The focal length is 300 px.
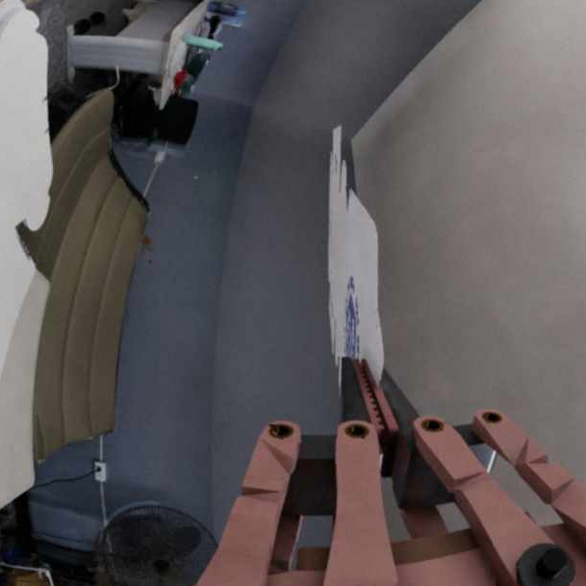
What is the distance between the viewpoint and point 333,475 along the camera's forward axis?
6.4 centimetres

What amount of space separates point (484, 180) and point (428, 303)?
90.7 centimetres

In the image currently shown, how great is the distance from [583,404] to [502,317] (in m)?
0.652

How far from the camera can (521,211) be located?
128.5 cm

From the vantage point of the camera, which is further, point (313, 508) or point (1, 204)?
point (1, 204)

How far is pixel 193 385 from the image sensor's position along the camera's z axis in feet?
6.226

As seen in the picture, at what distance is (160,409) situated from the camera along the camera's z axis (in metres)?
1.758

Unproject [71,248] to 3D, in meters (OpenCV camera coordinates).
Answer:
(-1.252, -0.260, 1.392)

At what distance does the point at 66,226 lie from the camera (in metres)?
1.310

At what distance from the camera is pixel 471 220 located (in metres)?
1.625

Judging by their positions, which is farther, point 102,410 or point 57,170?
point 102,410

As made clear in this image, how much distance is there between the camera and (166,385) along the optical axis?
182.8 cm

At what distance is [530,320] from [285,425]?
1615mm

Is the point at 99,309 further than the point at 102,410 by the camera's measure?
Yes

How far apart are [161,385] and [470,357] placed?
6.325ft

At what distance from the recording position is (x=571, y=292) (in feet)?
3.205

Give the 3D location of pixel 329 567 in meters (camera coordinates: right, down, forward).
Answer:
(0.004, 0.039, 0.031)
